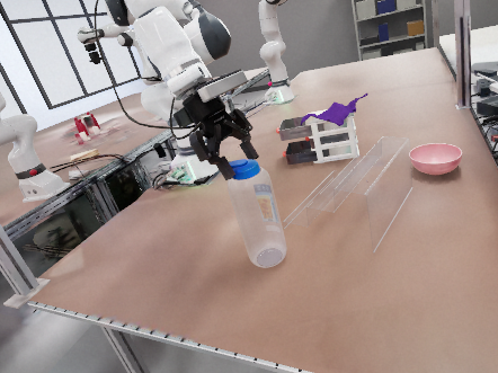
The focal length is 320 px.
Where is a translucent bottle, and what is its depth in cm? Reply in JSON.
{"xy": [266, 219], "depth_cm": 67.7}
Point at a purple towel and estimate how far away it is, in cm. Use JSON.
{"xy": [339, 110], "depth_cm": 109.1}
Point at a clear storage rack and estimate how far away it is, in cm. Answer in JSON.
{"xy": [379, 187], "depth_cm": 69.3}
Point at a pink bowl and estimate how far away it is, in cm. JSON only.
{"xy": [436, 156], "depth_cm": 96.8}
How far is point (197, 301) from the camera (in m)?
0.69
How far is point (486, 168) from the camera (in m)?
0.89
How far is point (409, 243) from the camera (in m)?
0.70
